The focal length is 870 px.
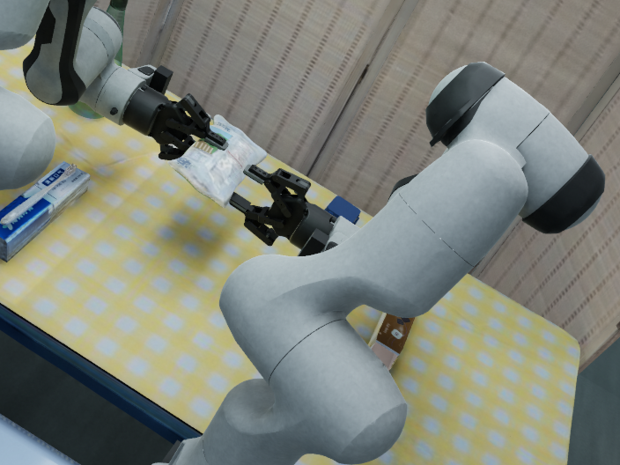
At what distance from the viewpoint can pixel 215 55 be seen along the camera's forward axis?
83.02 inches

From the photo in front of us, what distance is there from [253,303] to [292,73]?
1.22 meters

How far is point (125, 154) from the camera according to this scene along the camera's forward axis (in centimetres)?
162.3

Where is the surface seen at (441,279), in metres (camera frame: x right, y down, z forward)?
(0.133, 0.047, 0.887)

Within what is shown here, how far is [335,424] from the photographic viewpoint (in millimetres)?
880

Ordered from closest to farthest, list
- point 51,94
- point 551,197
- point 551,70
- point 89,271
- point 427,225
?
1. point 427,225
2. point 551,197
3. point 51,94
4. point 89,271
5. point 551,70

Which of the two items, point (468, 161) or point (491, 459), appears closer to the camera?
point (468, 161)

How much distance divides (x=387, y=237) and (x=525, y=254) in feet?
4.23

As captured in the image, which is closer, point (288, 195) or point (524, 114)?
point (524, 114)

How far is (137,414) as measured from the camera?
49.04 inches

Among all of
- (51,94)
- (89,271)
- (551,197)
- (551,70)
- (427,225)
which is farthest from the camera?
(551,70)

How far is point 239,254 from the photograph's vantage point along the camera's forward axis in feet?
5.10

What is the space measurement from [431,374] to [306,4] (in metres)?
0.91

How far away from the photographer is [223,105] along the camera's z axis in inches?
85.64

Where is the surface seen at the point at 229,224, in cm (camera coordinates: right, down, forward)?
(-15.0, -1.6, 160.5)

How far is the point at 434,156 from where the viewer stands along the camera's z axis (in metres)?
2.12

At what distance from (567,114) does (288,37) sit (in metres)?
0.67

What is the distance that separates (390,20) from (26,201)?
3.108 ft

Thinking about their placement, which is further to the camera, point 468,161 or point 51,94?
point 51,94

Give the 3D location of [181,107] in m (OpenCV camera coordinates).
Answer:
(-0.211, -0.206, 1.408)

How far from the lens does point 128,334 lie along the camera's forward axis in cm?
132.1

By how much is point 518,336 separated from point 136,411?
2.670 ft

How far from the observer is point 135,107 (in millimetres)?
1400
